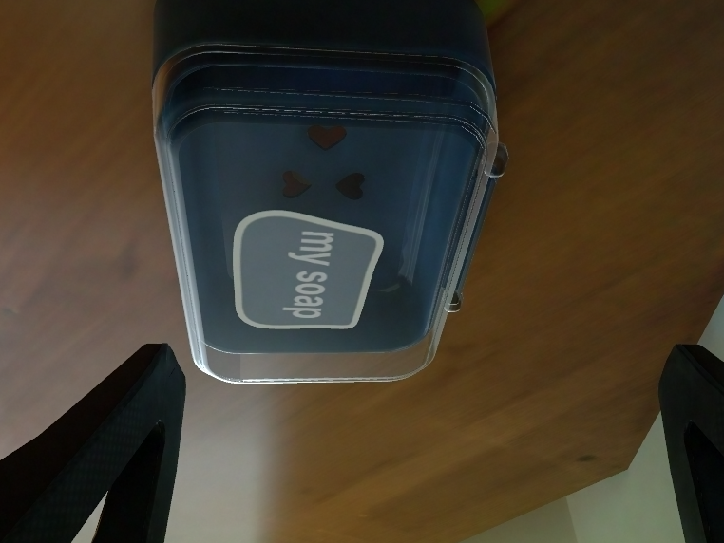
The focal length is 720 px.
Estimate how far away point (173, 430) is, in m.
0.13
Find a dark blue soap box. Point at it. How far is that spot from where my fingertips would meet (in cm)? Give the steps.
Where the fingertips would meet: pixel (422, 367), depth ≈ 13.9 cm
Dark blue soap box: pixel (377, 96), depth ≈ 15.9 cm
Forward = object depth - fingertip depth = 15.9 - 13.9 = 2.0 cm
Right of the fingertips ≈ -0.9 cm
Down from the fingertips ≈ -5.8 cm
Total distance = √(forward² + right² + down²) = √(2.0² + (-0.9)² + (-5.8)²) = 6.2 cm
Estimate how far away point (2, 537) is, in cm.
8.2
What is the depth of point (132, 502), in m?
0.12
